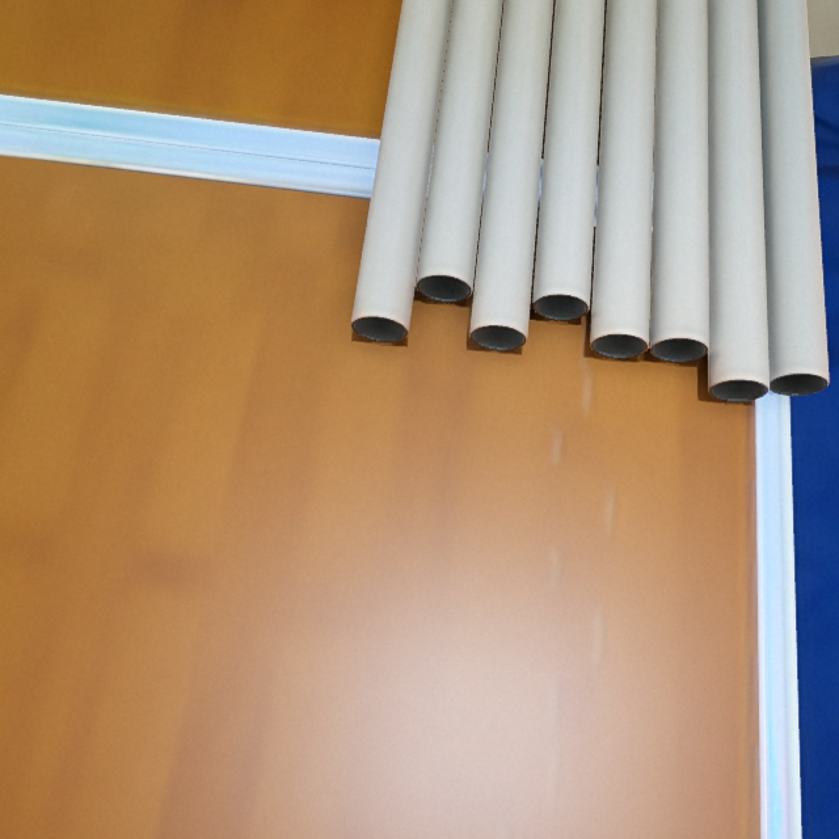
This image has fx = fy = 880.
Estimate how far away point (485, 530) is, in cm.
23.1
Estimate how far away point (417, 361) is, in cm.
24.7
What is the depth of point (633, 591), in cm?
22.7
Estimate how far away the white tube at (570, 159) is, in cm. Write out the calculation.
Real size ~ 1.5 cm
Endpoints: (544, 158), (596, 161)
Size in the image = sqrt((596 - 544)**2 + (161 - 158)**2) = 52 px
Distance = focal length * real size / size in the image = 880 * 1.5 / 52 = 25.4 cm
